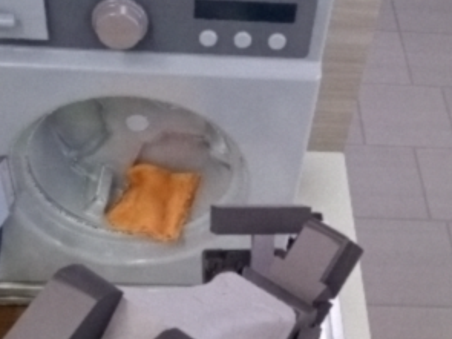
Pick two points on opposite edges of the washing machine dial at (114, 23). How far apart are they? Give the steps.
True size ≈ 5.0 cm
Edge pixels: (91, 23), (148, 23)
Size in pixels = 148 − 91 = 57 px
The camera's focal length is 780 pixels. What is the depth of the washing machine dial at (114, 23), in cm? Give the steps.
Distance from the camera = focal length × true size / size in pixels = 780 × 5.0 / 57 = 68.4 cm
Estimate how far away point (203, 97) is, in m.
0.745
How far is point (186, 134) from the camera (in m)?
0.927
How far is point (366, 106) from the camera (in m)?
2.603
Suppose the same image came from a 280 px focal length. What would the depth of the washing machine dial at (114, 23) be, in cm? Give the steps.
Distance from the camera = focal length × true size / size in pixels = 280 × 5.0 / 57 = 24.6 cm
